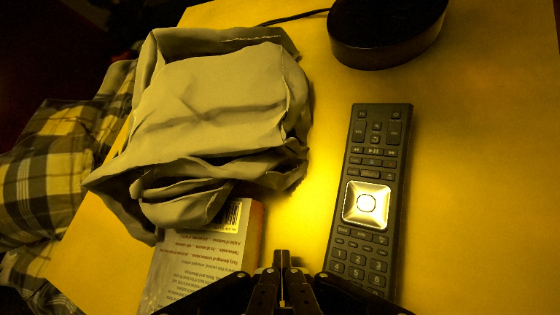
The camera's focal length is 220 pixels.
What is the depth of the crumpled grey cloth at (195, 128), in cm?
21.6
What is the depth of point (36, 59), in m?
1.26
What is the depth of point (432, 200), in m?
0.17
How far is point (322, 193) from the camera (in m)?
0.21
